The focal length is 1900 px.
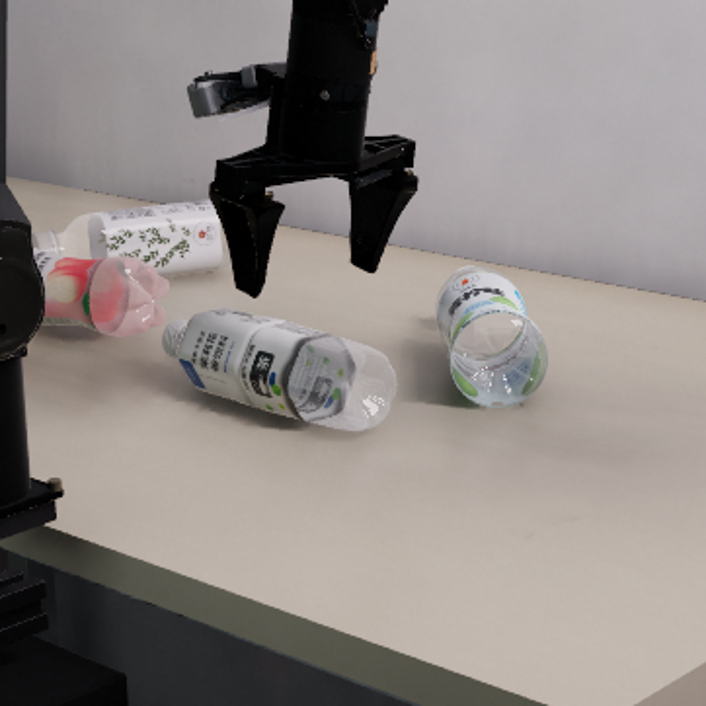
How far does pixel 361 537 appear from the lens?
1103mm

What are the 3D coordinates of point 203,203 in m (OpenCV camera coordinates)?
(-0.136, -0.137, 1.742)

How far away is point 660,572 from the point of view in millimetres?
1042

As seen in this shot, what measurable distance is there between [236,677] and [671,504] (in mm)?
1107

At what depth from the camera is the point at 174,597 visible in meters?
1.06

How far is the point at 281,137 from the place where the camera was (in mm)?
1249

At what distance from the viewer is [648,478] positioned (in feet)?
3.90

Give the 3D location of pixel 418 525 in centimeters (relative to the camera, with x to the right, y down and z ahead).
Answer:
(3.9, 10.2, 111.9)

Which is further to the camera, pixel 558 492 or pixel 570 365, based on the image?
pixel 570 365

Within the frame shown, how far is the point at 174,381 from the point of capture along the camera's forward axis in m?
1.42

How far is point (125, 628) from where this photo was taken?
7.514 ft

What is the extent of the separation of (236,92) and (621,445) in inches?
13.79

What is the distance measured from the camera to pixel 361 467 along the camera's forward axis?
1.22 metres

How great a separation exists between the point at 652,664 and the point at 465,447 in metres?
0.35

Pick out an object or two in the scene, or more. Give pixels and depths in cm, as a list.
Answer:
- bottle [324, 385]: 126.0 cm

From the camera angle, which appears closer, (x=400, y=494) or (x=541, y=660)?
(x=541, y=660)

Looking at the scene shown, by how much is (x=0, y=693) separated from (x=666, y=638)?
36.9 centimetres

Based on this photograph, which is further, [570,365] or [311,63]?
[570,365]
